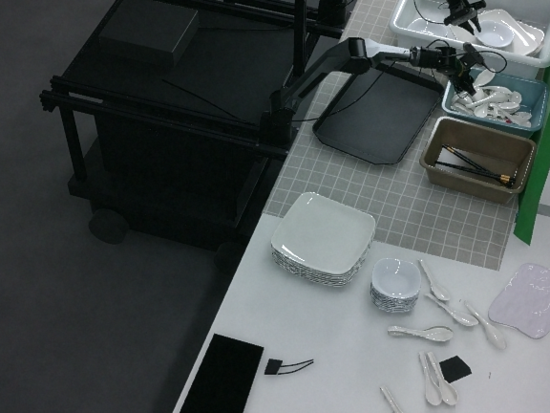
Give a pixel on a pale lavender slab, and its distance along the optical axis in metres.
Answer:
(524, 306), 2.426 metres

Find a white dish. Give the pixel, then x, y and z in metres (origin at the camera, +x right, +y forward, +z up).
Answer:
[503, 35], at (0.750, 3.084, 0.559)

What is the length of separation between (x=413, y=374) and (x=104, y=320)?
53.76 inches

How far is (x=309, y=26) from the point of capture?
10.533 ft

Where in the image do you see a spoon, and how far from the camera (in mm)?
(435, 394), 2271 mm

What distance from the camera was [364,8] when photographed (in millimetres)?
3247

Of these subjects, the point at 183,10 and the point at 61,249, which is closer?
the point at 183,10

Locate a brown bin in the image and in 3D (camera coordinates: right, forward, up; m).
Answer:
(510,146), at (0.686, 2.738, 0.174)

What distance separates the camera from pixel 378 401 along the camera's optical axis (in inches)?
89.27

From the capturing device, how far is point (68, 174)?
3757mm

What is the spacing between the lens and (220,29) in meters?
3.229

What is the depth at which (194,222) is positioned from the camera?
3311 millimetres

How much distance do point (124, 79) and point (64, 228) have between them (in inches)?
30.43

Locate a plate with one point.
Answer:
(327, 246)

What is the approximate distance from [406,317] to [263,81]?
1.014 meters

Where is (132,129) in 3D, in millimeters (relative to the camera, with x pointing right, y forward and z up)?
(-482, 3207, 260)

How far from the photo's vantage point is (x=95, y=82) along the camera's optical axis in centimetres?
305.7

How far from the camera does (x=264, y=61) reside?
3.127m

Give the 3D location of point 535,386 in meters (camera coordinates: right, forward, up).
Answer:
(0.635, 2.292, -0.439)

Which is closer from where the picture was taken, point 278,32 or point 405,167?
point 405,167

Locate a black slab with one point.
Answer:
(213, 379)

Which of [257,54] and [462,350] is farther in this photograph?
[257,54]

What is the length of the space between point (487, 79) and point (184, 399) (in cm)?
136.5
